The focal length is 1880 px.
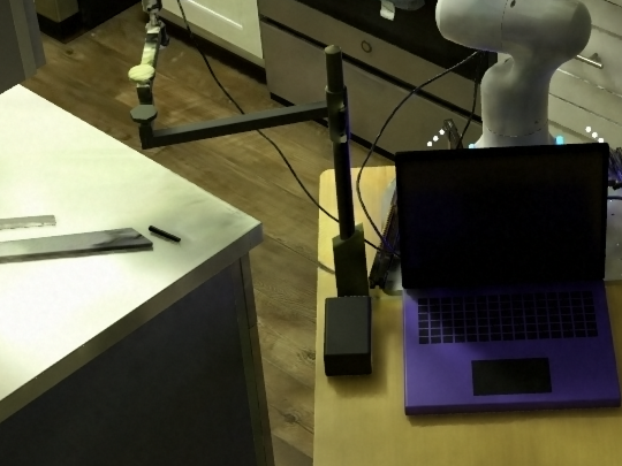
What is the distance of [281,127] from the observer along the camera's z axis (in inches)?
188.14

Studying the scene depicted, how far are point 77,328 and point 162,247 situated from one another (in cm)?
21.8

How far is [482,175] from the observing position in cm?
293.6

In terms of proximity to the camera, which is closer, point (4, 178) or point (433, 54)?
point (4, 178)

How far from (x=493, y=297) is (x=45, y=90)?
7.311ft

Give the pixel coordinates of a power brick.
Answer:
(342,312)

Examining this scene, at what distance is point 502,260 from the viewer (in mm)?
3048

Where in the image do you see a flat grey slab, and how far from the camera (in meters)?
(57, 247), 2.989 meters

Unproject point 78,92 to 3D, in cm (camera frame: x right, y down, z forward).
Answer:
(-61.5, -37.2, 496.9)

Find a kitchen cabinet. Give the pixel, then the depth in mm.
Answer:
(262, 400), 3263 mm

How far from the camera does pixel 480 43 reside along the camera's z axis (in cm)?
303.3

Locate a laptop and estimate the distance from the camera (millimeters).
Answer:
[472,218], 2992 millimeters

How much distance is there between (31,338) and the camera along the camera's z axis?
283.8cm

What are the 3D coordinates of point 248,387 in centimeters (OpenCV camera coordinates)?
(-10.8, 26.5, 321.2)

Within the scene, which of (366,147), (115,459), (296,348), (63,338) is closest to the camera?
(63,338)

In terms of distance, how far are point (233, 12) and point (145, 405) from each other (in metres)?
1.98

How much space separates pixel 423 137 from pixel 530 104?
4.598ft

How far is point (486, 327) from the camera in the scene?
3.00 meters

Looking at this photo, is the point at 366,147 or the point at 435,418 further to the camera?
the point at 366,147

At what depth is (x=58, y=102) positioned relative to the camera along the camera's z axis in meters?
4.94

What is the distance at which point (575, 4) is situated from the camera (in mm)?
2976
